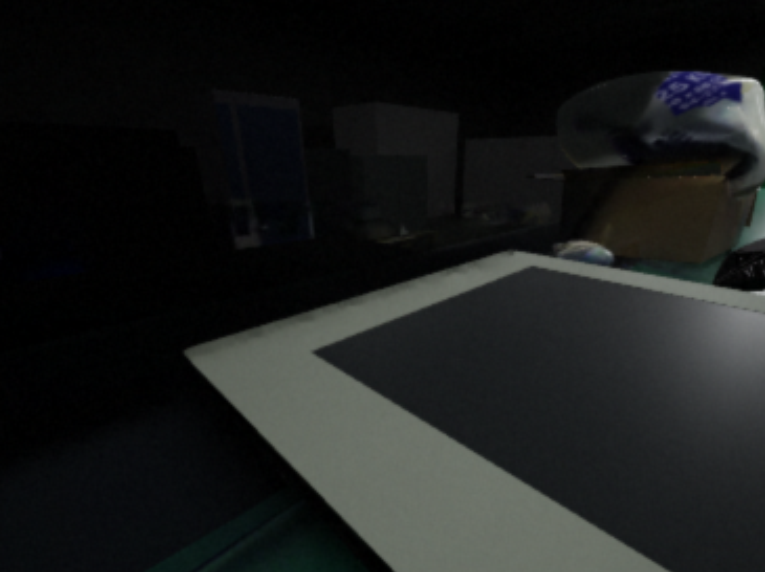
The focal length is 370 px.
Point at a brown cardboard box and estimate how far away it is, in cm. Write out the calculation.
Position in the image: (619, 195)
Endpoints: (641, 163), (646, 257)
Span in the image = sqrt((646 - 641)^2 + (257 - 163)^2) = 94 px
True span: about 17.9 cm
Distance from the camera = focal length * true span / span in the image = 370 * 17.9 / 94 = 70.5 cm
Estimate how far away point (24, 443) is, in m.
0.28
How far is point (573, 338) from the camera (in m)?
0.34
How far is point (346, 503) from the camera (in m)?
0.17
